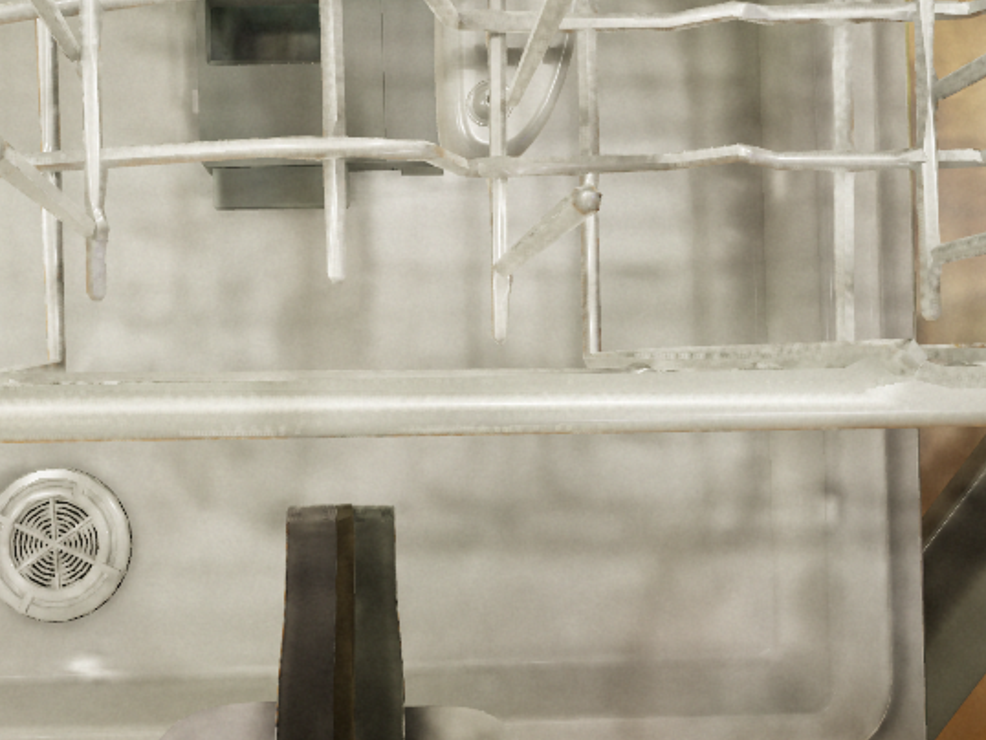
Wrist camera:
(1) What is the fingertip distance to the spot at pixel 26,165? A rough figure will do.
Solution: 8 centimeters.
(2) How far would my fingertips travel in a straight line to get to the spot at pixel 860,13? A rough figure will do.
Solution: 20 centimeters.
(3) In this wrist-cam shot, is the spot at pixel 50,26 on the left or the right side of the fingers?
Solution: Left.
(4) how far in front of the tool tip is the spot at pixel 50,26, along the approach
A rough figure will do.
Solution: 12 centimeters.
